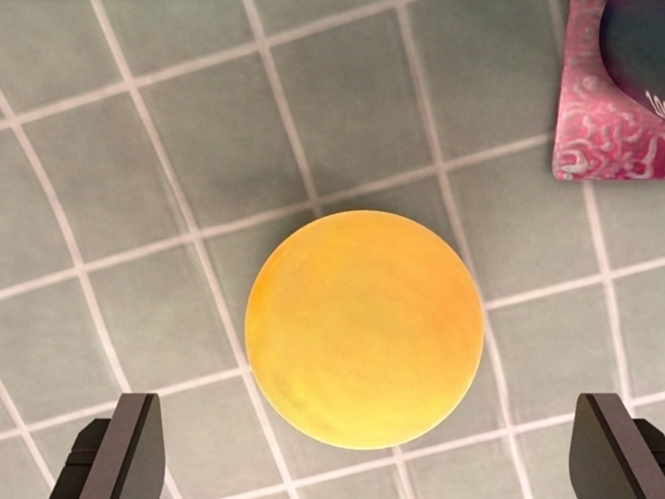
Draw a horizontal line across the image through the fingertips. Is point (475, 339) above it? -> Yes
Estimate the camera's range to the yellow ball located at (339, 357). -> About 7.8 inches
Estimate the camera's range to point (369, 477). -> About 11.4 inches
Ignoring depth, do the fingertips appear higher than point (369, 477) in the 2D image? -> Yes
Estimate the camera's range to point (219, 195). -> About 9.7 inches
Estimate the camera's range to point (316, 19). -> About 8.9 inches
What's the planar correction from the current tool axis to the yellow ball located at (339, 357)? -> Left by 0.2 inches, up by 0.2 inches
